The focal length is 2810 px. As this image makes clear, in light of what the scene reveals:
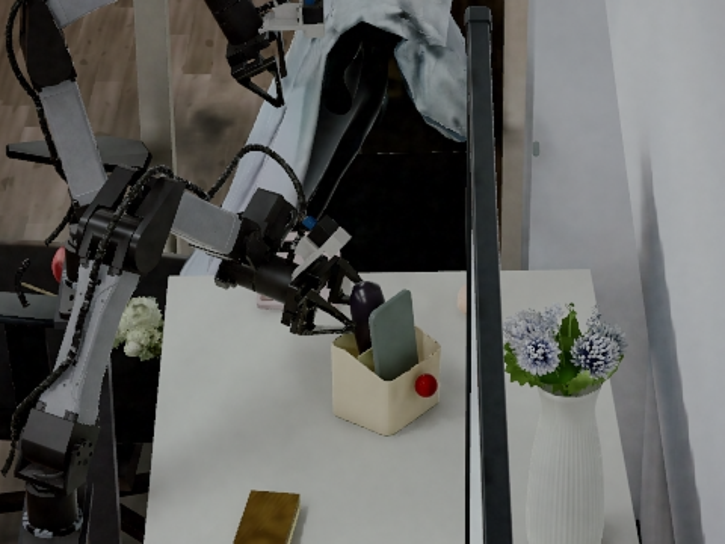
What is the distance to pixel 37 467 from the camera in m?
3.469

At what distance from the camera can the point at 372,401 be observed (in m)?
3.666

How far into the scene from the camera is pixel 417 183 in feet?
16.002

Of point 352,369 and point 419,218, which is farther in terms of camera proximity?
point 419,218

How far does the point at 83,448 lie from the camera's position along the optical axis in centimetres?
343.3

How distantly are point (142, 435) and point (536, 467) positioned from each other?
109.8cm

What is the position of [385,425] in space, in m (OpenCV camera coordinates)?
(0.031, 0.200, 3.671)

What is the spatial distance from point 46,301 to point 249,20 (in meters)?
0.616

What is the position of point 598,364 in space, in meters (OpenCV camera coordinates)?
(0.276, 0.108, 3.279)

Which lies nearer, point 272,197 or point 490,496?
point 490,496

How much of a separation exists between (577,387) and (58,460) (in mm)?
640

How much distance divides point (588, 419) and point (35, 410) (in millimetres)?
676

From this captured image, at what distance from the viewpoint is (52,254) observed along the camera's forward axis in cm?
475.9

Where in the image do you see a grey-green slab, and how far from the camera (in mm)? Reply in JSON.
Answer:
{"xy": [390, 318], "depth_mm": 3633}

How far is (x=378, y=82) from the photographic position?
13.855 feet

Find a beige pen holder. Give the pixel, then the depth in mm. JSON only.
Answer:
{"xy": [390, 416], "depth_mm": 3665}

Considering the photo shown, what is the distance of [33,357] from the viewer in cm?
424.0

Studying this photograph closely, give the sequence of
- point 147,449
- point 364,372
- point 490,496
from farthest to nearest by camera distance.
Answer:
point 147,449 > point 364,372 > point 490,496

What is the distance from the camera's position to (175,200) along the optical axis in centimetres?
346.2
